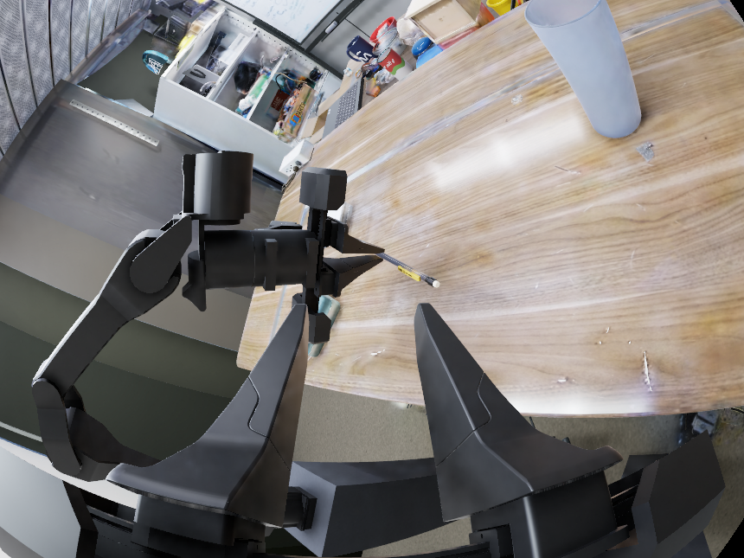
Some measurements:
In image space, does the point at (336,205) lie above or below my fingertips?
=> above
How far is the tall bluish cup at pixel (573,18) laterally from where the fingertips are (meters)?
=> right 0.236 meters
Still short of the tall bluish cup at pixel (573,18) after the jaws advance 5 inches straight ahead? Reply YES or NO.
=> YES
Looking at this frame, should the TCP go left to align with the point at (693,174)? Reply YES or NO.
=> NO
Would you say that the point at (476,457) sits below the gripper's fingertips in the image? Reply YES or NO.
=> YES
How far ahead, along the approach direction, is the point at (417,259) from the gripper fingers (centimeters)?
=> about 28.5 centimeters
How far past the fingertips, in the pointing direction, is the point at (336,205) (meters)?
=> about 0.192 meters
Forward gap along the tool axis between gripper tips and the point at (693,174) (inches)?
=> about 4.8 inches
